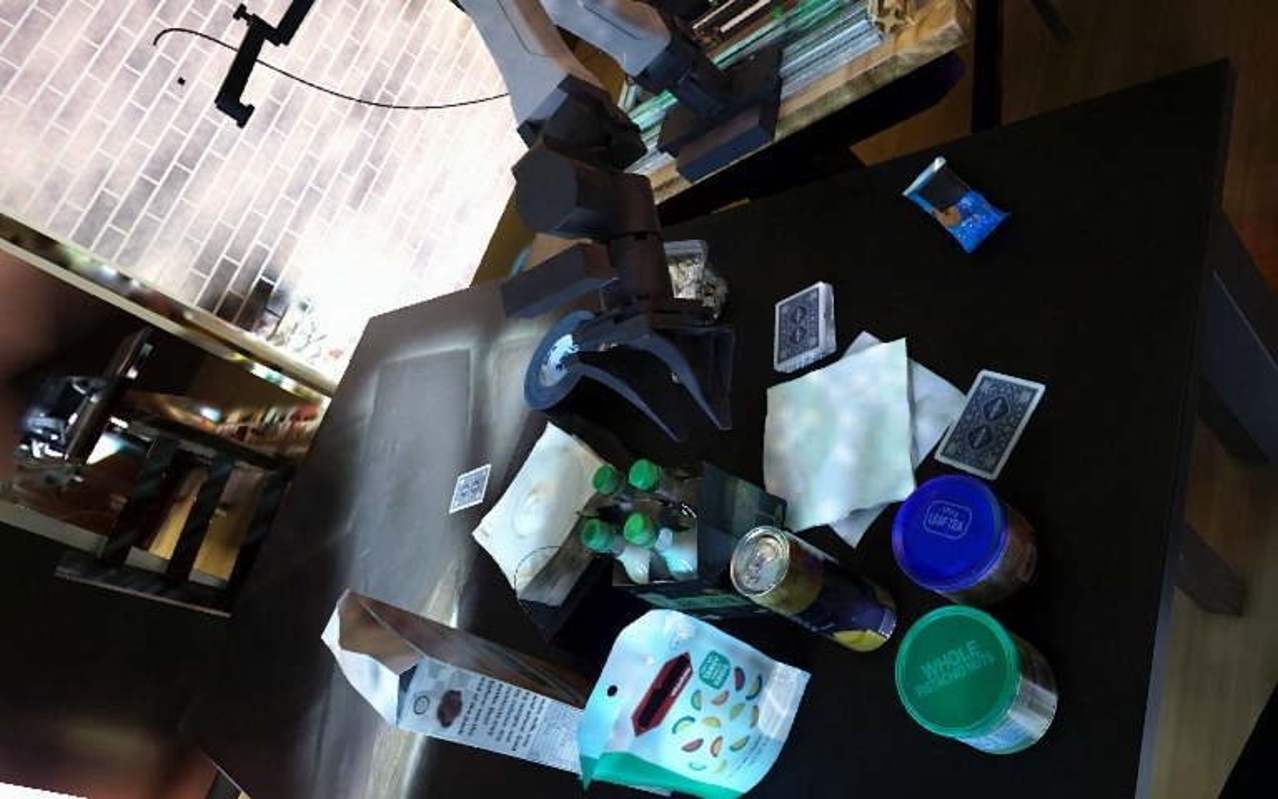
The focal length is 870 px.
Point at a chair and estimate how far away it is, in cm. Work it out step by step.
Location: (253, 460)
Endpoints: (141, 595), (216, 434)
Span in pixels = √((216 − 141)² + (595 − 434)²) = 178 px
True span ≈ 40.0 cm
Distance from the camera = focal length × true span ÷ span in pixels = 870 × 40.0 ÷ 178 = 195.5 cm
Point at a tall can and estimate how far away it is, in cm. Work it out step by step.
Location: (851, 598)
Endpoints: (797, 622), (830, 557)
Span in pixels = √((830 − 797)² + (622 − 557)²) = 73 px
True span ≈ 5.4 cm
Distance from the camera = focal length × true span ÷ span in pixels = 870 × 5.4 ÷ 73 = 64.4 cm
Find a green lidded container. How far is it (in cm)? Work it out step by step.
Location: (939, 691)
Endpoints: (958, 605), (958, 737)
Span in pixels = 737 − 605 = 132 px
True span ≈ 8.6 cm
Distance from the camera = focal length × true span ÷ span in pixels = 870 × 8.6 ÷ 132 = 56.7 cm
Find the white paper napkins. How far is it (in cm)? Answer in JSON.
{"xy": [827, 421], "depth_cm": 84.3}
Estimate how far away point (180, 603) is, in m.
1.902
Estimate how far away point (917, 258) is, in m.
0.866
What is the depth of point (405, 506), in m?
1.468
